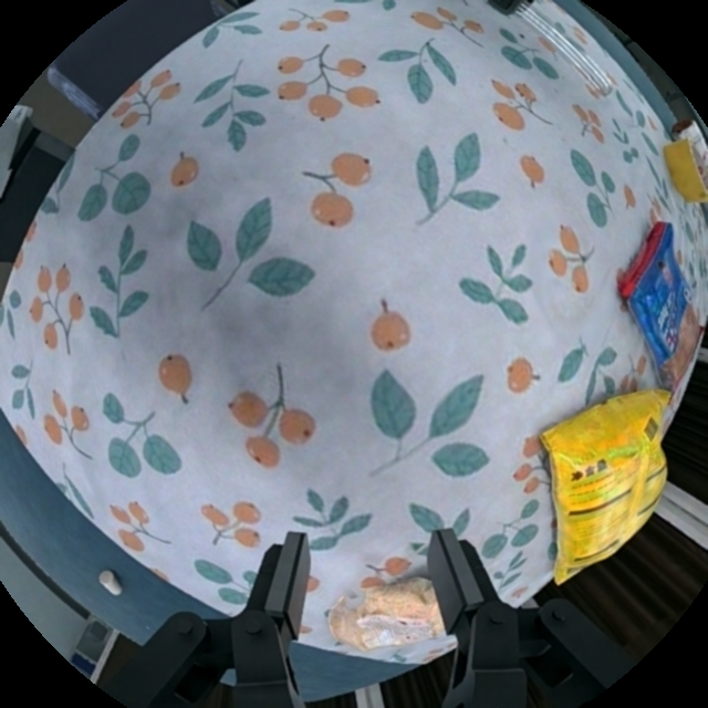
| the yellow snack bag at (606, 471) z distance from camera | 6 inches |
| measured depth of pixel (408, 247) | 6 inches |
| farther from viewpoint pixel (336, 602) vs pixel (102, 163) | pixel (336, 602) |
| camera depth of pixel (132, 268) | 6 inches |
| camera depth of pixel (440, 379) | 7 inches |
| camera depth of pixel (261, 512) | 7 inches |
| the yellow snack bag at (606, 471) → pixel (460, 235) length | 8 inches |
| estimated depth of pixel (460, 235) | 6 inches |
